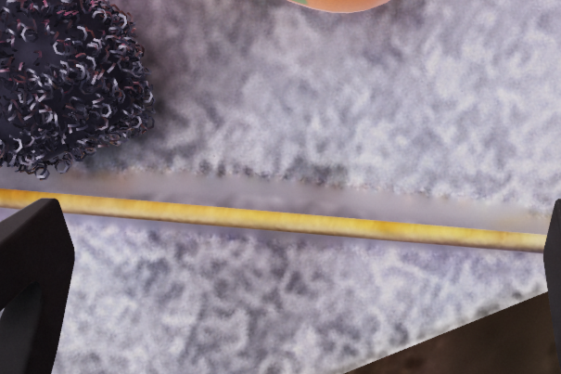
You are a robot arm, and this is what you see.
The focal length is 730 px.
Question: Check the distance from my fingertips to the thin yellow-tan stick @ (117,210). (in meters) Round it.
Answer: Around 0.11 m

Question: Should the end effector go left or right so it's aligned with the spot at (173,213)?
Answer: Left

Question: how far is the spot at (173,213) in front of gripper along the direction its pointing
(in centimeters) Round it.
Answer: Around 7 cm

